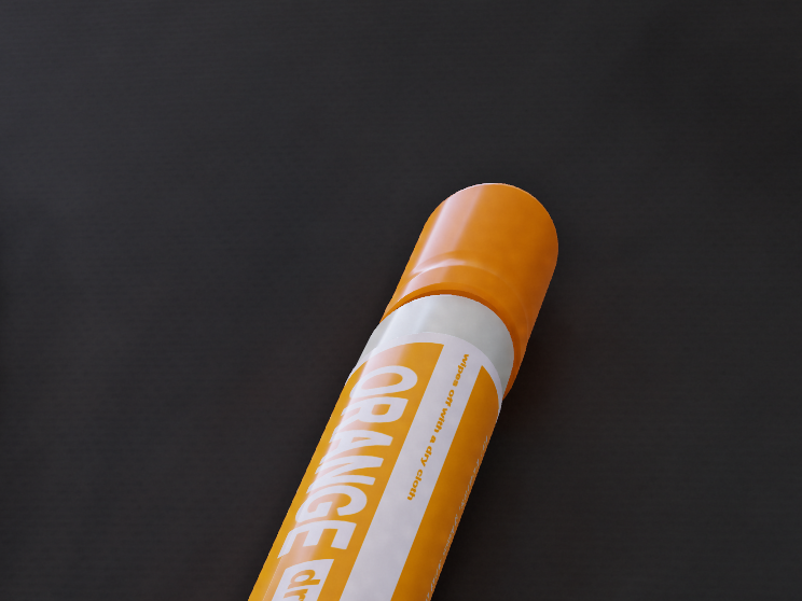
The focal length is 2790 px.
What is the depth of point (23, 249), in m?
0.384
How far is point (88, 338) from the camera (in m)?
0.366
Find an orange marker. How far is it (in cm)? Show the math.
Pixel: (431, 443)
Edges: (323, 433), (467, 498)
Apparent size = sqrt((467 - 323)^2 + (498 - 433)^2) = 158 px
Real size: about 1.8 cm
Depth = focal length * real size / apparent size = 2790 * 1.8 / 158 = 31.8 cm
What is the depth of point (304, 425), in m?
0.346
